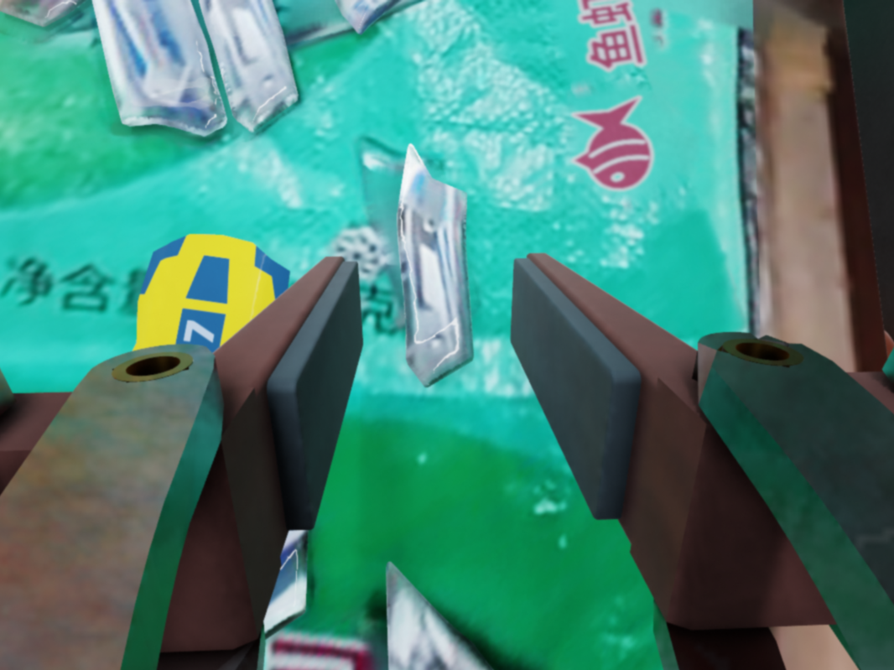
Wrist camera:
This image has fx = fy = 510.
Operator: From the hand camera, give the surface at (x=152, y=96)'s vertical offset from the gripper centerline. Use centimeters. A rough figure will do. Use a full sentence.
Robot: In the gripper's own frame, the surface at (x=152, y=96)'s up/down displacement from the approach line is 5 centimetres up.
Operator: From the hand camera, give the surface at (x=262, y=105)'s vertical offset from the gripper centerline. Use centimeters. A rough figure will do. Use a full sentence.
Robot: In the gripper's own frame, the surface at (x=262, y=105)'s up/down displacement from the approach line is 4 centimetres up.
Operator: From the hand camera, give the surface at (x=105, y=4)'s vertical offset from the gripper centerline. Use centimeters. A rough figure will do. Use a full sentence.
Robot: In the gripper's own frame, the surface at (x=105, y=4)'s up/down displacement from the approach line is 7 centimetres up.
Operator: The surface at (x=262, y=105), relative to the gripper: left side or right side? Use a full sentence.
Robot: Aligning the TCP with the surface at (x=262, y=105) requires a shift to the left.
